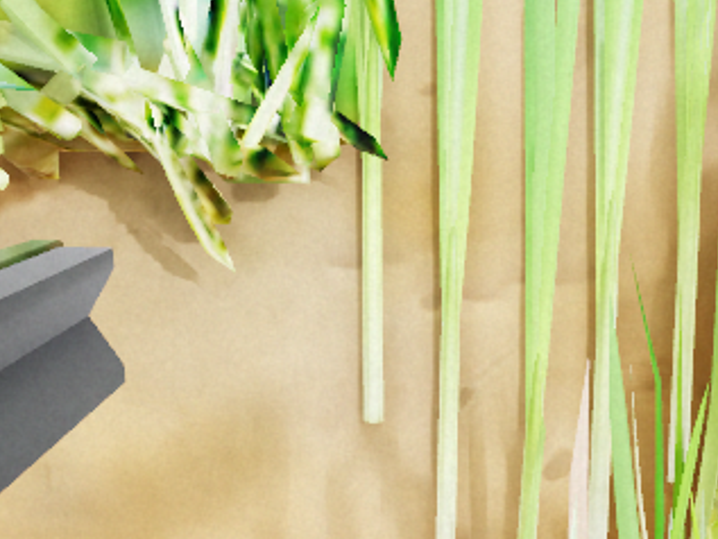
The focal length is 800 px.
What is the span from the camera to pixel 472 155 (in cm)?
22.3

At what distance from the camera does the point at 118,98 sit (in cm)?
18.8

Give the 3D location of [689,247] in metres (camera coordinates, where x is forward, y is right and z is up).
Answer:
(0.216, 0.091, 0.006)

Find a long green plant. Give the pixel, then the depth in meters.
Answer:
(454, 28), 0.221 meters

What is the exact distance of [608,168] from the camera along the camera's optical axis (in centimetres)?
21.8

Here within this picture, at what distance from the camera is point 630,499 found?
0.538ft

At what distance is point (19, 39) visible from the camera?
0.170 metres

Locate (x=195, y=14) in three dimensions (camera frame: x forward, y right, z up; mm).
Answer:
(202, -38, 60)

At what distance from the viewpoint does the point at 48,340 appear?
4.17 inches

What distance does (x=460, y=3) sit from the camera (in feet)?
0.724

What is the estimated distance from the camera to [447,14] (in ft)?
0.728
